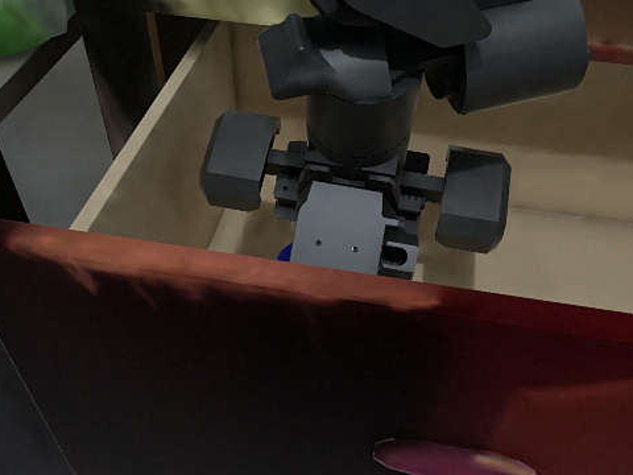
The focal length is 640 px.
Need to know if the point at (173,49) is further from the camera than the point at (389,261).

Yep.

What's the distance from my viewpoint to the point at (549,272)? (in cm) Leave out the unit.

53.6

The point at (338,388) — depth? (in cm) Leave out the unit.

29.8

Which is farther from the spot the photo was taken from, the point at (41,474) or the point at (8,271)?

point at (41,474)

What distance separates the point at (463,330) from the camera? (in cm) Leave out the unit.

25.2

